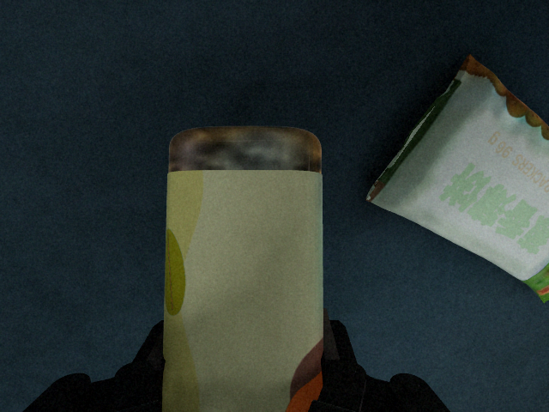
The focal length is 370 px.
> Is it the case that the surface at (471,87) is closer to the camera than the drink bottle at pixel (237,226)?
no
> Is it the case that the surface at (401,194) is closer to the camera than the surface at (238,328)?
no
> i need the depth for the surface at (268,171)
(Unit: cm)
12.6 centimetres
